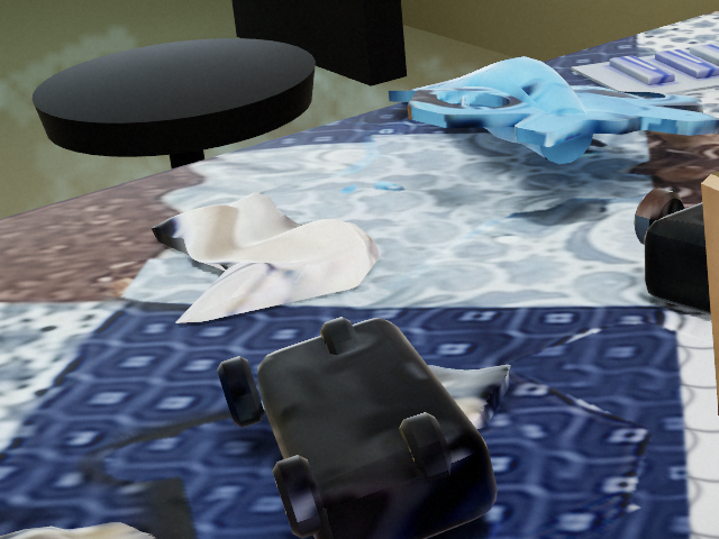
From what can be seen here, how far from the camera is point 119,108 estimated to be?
179.9 cm

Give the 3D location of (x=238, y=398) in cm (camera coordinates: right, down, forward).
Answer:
(-3.7, 4.0, 42.0)

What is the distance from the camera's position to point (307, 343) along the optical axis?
1.445ft

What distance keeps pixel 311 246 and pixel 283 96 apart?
4.214 ft

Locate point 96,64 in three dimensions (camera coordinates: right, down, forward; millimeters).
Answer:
(-390, -303, 2017)

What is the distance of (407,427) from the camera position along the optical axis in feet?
1.225

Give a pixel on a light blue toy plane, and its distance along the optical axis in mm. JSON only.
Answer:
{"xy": [512, 85], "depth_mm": 622}

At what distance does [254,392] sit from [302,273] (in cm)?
11.9

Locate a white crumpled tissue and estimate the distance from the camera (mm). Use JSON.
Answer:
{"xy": [283, 257], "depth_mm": 556}

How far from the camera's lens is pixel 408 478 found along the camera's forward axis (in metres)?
0.368

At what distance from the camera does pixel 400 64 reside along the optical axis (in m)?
1.883

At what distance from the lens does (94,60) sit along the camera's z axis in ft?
6.725

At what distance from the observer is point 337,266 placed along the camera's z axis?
539 mm

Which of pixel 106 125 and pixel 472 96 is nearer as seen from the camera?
pixel 472 96

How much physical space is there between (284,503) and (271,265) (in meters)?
0.183

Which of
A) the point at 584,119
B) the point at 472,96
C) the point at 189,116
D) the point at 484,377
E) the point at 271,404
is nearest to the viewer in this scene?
the point at 271,404

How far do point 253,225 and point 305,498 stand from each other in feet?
0.837

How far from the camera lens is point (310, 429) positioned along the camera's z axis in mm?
394

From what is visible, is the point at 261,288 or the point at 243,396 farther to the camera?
the point at 261,288
